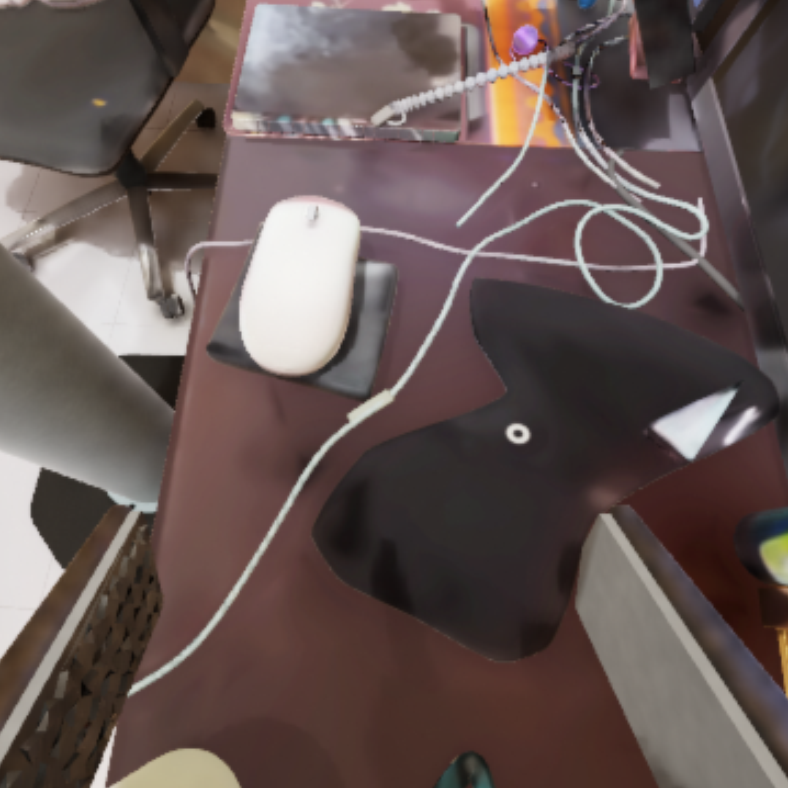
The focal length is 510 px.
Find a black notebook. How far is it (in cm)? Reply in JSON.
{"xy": [330, 53], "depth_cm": 42.0}
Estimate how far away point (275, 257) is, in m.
0.285
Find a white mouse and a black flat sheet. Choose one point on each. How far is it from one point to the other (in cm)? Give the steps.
White mouse: pixel (299, 297), depth ≈ 27.6 cm
Black flat sheet: pixel (391, 532), depth ≈ 27.9 cm
Offset across the image ≈ 13.7 cm
Depth offset = 27.9 - 27.6 = 0.3 cm
Total distance = sqrt(offset across the image^2 + depth offset^2) = sqrt(13.7^2 + 0.3^2) = 13.7 cm
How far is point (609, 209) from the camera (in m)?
0.364
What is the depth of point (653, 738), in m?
0.077
